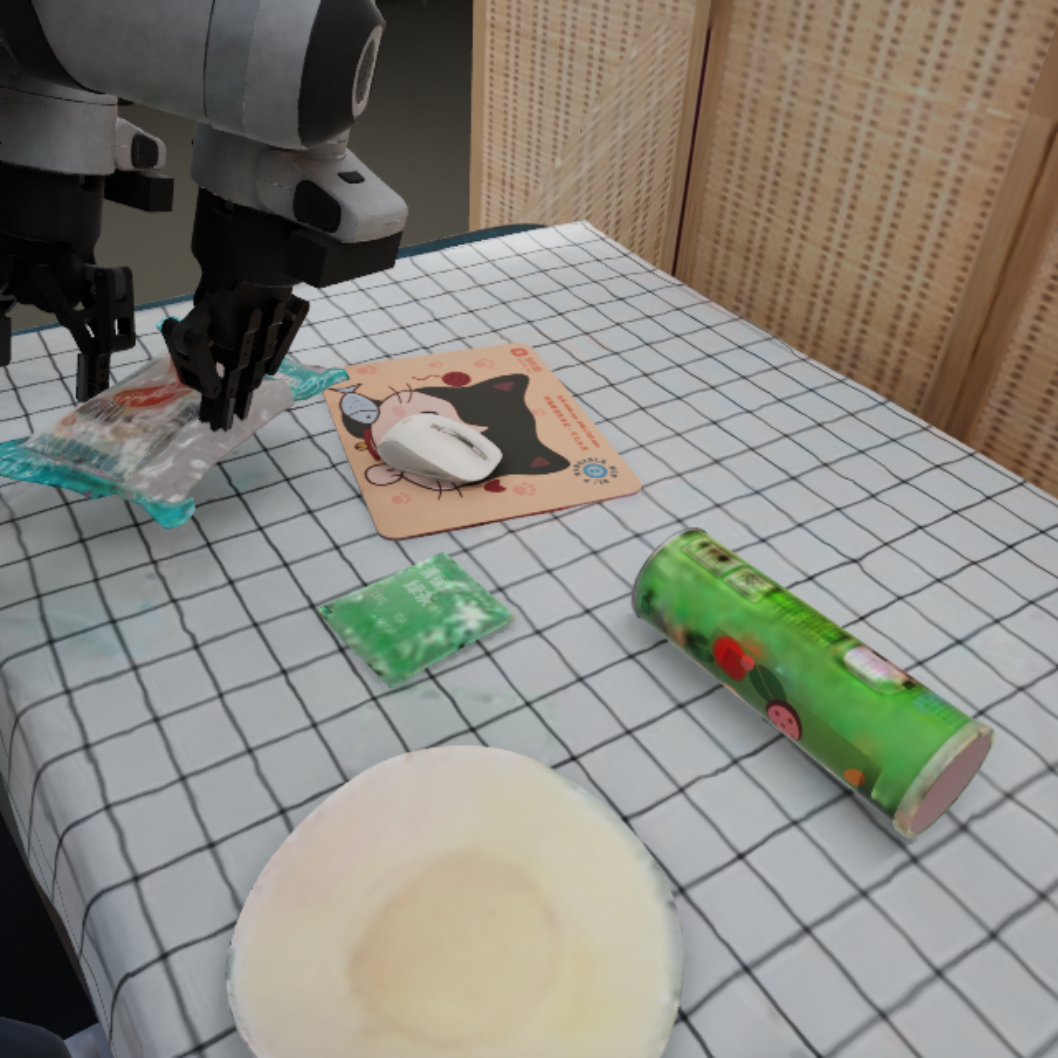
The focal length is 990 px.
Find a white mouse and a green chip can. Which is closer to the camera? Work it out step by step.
White mouse: pixel (463, 450), depth ≈ 75.4 cm
Green chip can: pixel (819, 657), depth ≈ 53.5 cm
Compare the depths: 53.5 < 75.4
Closer to the camera: green chip can
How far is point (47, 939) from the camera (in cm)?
67.7
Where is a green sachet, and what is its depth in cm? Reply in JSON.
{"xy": [404, 619], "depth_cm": 63.4}
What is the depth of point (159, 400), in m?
0.680
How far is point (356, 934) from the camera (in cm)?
46.5
